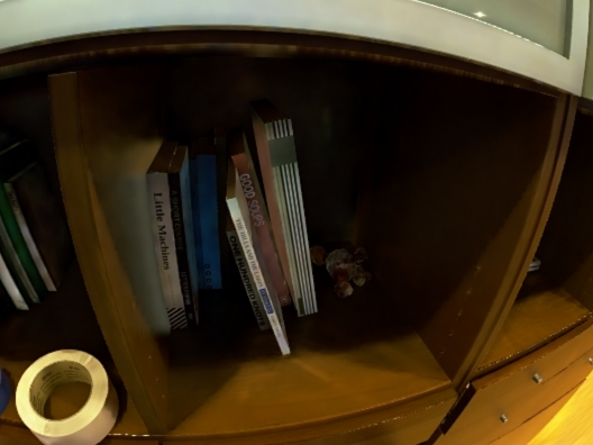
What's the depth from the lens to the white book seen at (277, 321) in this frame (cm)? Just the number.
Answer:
36.5
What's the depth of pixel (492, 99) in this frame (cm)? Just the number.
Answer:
27.9
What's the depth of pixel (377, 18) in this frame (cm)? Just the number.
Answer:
13.5
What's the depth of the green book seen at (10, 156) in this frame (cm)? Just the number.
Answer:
36.6
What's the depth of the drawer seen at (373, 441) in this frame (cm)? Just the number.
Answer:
34.5
